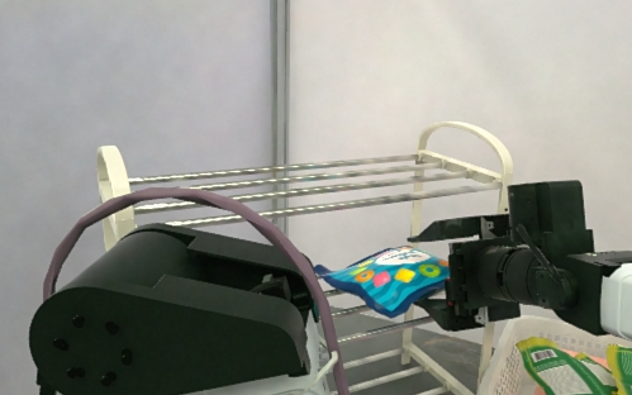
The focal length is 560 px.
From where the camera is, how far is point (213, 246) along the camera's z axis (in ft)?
1.035

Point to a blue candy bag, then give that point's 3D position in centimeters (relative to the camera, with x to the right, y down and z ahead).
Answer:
[424, 274], at (13.3, 9.3, 67.5)

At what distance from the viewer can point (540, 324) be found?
0.864 m

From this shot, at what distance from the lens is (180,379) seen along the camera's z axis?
257 mm

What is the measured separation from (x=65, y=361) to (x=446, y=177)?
536mm

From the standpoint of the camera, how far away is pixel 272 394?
26.9 cm

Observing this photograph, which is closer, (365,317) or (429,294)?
(429,294)

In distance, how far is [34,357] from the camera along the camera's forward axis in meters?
0.260

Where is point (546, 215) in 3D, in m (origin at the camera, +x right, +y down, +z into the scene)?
(0.212, 0.017, 0.511)

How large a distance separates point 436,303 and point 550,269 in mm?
224

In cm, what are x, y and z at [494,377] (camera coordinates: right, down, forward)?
(23.5, 23.8, 72.7)

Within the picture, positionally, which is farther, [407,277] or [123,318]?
[407,277]

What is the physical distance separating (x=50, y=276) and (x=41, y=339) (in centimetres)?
5.8

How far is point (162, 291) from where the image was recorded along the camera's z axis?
25.5 centimetres

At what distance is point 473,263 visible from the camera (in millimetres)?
612

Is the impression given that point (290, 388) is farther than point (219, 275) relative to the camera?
No

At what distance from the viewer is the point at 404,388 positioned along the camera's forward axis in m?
0.859

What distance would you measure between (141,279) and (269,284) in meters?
0.063
